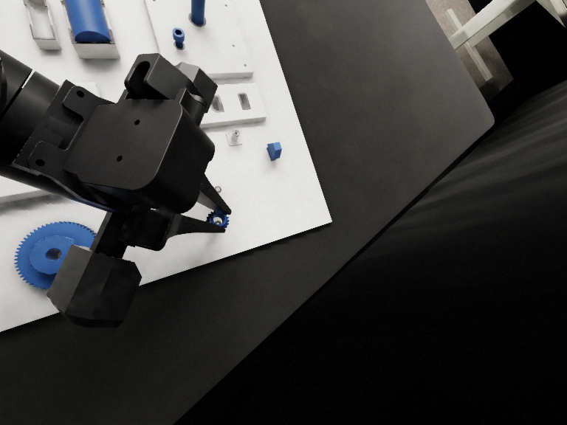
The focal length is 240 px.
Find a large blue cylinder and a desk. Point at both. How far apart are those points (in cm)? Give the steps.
Large blue cylinder: pixel (91, 21), depth ≈ 24.8 cm
Desk: pixel (486, 18), depth ≈ 110.7 cm
Gap across the image ≈ 130.9 cm
Depth gap = 110.7 − 24.8 = 85.9 cm
Distance = √(gap across the image² + depth gap²) = √(130.9² + 85.9²) = 156.6 cm
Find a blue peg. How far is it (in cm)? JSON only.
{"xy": [198, 7], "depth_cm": 29.3}
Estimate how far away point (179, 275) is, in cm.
27.0
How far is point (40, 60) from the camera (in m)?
0.254
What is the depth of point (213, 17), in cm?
32.4
